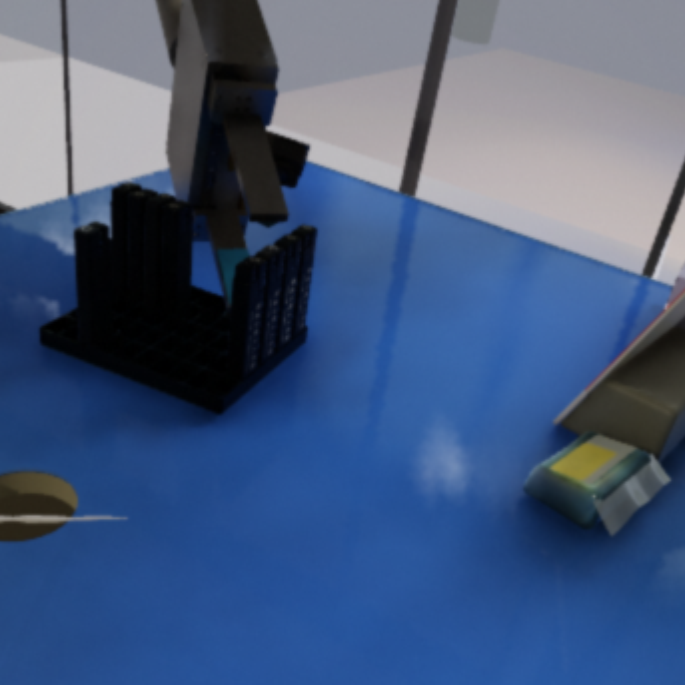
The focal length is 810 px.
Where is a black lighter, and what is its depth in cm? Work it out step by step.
Position in the image: (136, 222)
Endpoints: (129, 293), (143, 190)
Apparent size = √((143 - 129)² + (293 - 190)²) = 104 px
Actual size ≈ 6.8 cm
Depth = focal length · actual size / apparent size = 810 · 6.8 / 104 = 53.0 cm
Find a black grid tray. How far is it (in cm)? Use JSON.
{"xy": [162, 366], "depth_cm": 47.3}
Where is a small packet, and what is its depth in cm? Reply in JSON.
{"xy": [584, 482], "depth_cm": 41.4}
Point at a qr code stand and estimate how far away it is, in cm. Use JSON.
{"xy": [636, 404], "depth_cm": 46.1}
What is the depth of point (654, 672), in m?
0.351
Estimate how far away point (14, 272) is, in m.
0.553
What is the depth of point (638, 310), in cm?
67.6
